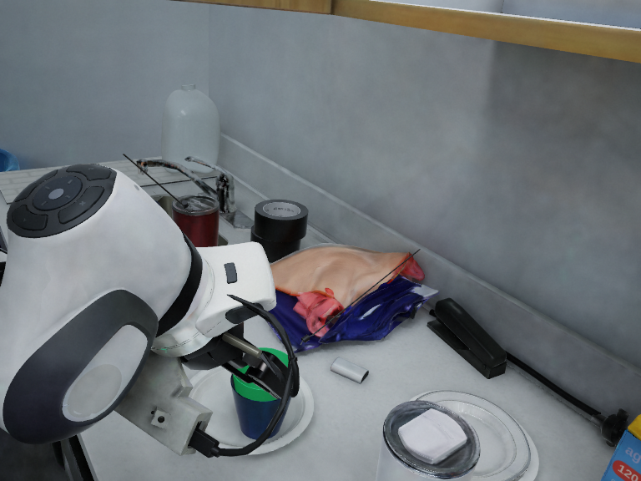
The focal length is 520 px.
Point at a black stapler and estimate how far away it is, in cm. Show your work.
Pixel: (471, 350)
Edge pixels: (434, 308), (505, 370)
Apparent size = √((505 − 434)² + (370 − 308)²) = 94 px
True size ≈ 15.1 cm
Distance from the camera = focal length × true size / apparent size = 520 × 15.1 / 94 = 83.5 cm
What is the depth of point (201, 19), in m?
2.13
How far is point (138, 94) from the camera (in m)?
2.10
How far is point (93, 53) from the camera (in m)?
1.94
